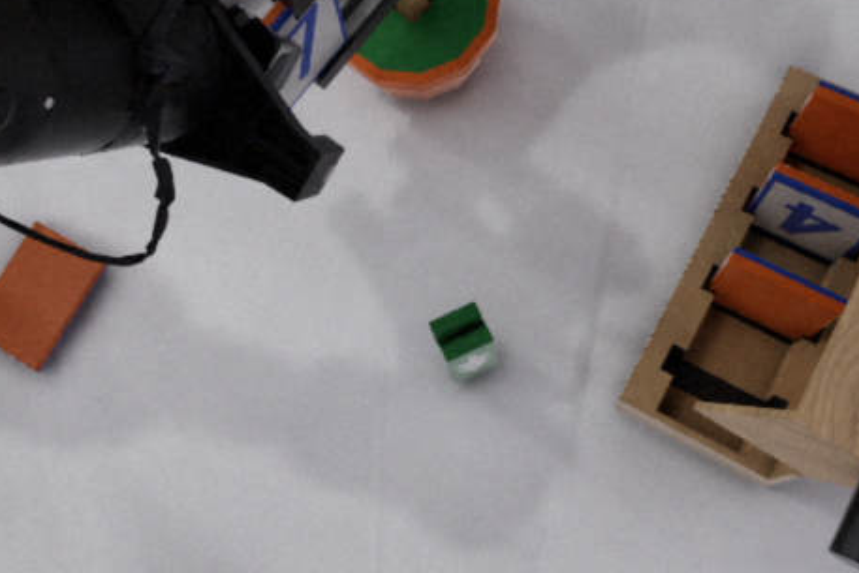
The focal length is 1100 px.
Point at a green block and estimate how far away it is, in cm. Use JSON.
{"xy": [472, 339], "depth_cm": 49.5}
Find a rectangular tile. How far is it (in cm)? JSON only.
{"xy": [27, 284], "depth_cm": 61.0}
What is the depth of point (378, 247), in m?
0.589
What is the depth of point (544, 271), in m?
0.569
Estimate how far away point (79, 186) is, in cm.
63.1
